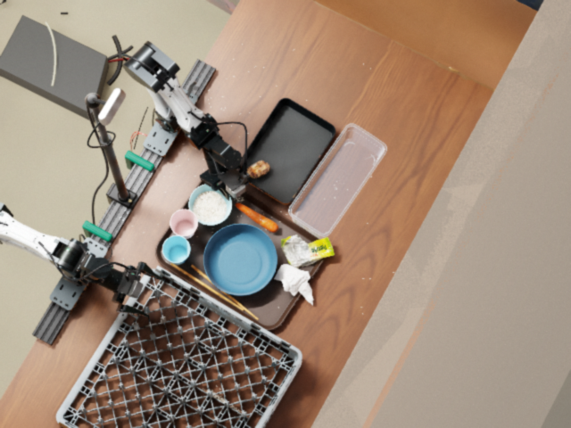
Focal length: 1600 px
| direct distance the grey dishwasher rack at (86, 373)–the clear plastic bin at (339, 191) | 0.86 m |
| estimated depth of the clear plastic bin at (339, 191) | 4.48 m |
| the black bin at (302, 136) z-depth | 4.51 m |
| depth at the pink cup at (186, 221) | 4.43 m |
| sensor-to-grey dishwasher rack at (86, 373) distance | 4.31 m |
